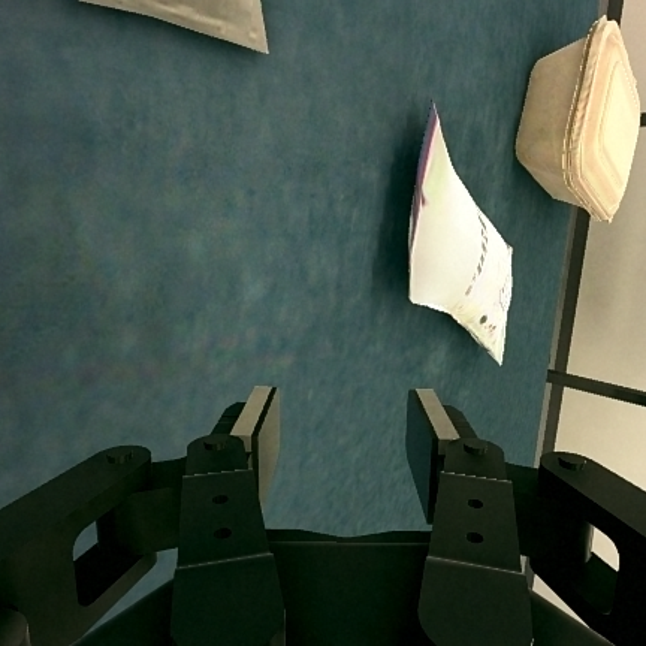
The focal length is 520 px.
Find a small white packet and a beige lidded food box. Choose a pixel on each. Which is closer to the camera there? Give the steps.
Small white packet: at (449, 240), depth: about 32.4 cm
Beige lidded food box: at (595, 171), depth: about 43.8 cm
Comparison: 32.4 < 43.8
Closer: small white packet
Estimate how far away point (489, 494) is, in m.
0.085
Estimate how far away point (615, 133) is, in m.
0.455
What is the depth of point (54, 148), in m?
0.167
